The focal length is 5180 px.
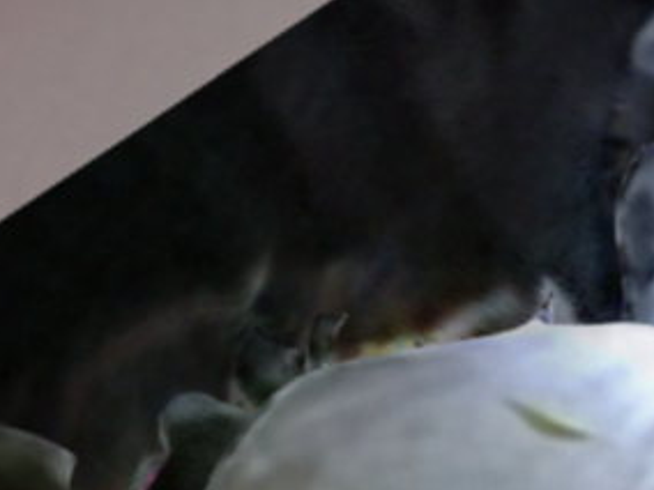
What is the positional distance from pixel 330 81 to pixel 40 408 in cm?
7.0

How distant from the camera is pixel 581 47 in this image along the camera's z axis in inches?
31.80

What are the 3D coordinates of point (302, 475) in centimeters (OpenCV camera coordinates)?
(-0.3, 3.3, 73.9)

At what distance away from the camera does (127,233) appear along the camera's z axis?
81.3 centimetres

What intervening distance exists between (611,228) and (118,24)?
46.7 cm

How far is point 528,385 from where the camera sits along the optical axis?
75.5cm

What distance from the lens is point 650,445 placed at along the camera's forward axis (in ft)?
2.433

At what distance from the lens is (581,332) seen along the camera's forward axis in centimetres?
76.8

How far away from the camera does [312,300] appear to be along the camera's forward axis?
84.8 centimetres

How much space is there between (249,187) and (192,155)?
0.54 inches

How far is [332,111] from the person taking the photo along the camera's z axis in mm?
820

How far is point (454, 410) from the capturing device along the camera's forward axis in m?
0.750

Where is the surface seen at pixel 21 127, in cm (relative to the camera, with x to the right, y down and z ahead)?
(-2.2, -0.9, 37.7)

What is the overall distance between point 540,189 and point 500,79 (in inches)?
0.99

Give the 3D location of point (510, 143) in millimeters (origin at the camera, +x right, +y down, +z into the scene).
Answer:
(29, -16, 830)

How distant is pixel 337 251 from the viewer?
32.96 inches
